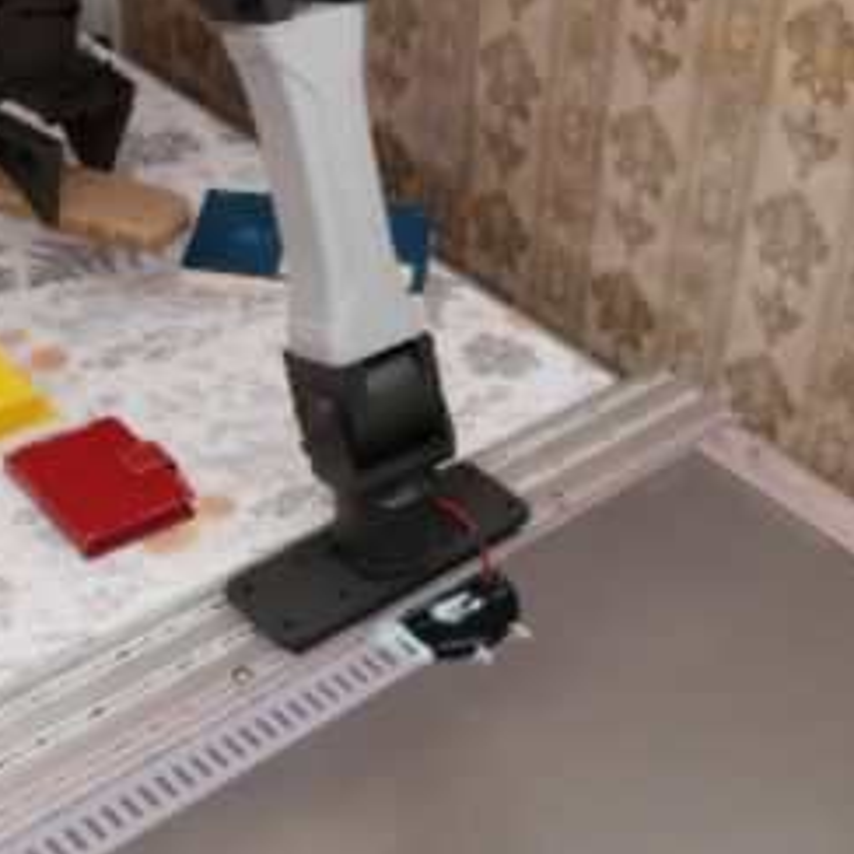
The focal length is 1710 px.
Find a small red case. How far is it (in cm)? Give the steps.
Location: (131, 488)
Edges: (40, 510), (170, 456)
Size in pixels = √((170 - 40)² + (510 - 456)²) = 141 px
Real size ≈ 8.8 cm
Distance = focal length · real size / size in pixels = 1710 · 8.8 / 141 = 106.7 cm
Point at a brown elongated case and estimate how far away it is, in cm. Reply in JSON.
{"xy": [113, 211], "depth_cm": 119.7}
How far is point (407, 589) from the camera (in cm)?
106.6
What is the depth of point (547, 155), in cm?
130.6
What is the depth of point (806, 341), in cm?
119.3
